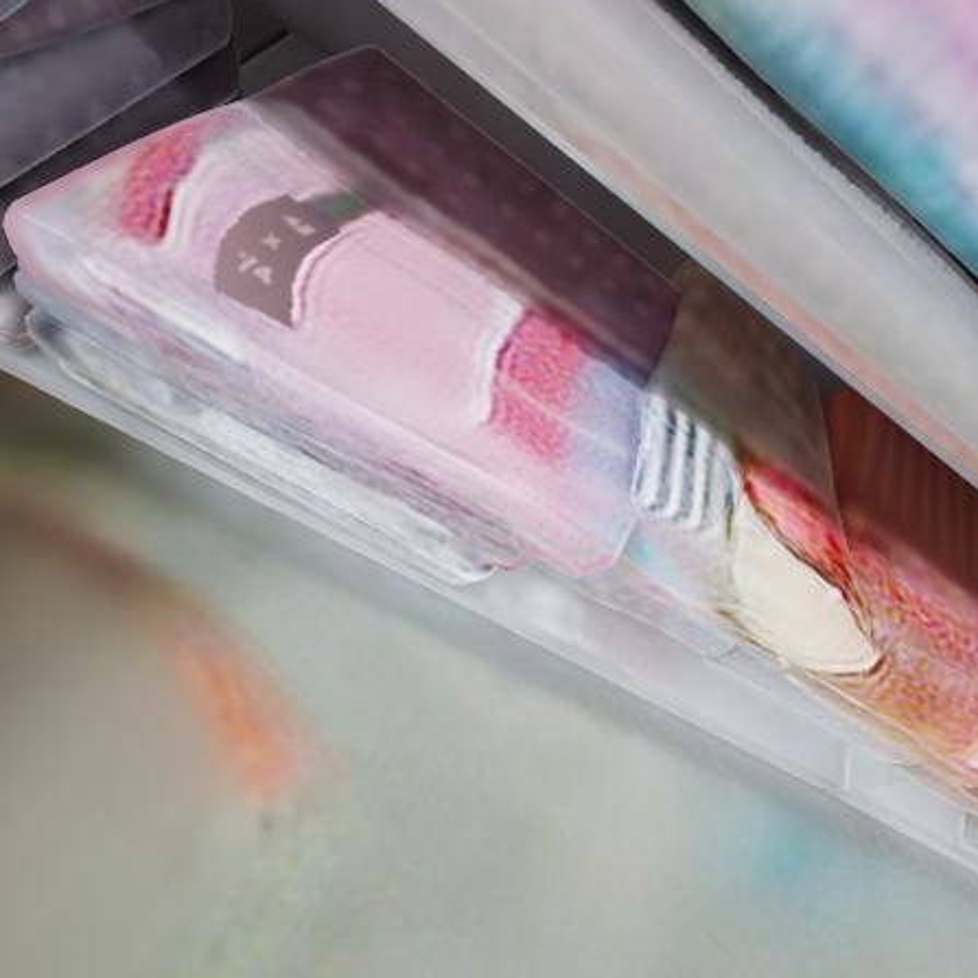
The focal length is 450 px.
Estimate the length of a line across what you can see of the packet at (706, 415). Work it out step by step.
Real size ≈ 32.1 cm
Edges: (676, 271), (754, 640)
Size in the image = √((754 - 676)² + (640 - 271)²) = 377 px
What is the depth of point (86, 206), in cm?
20.6
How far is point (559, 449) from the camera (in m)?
0.270
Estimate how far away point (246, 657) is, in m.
0.414
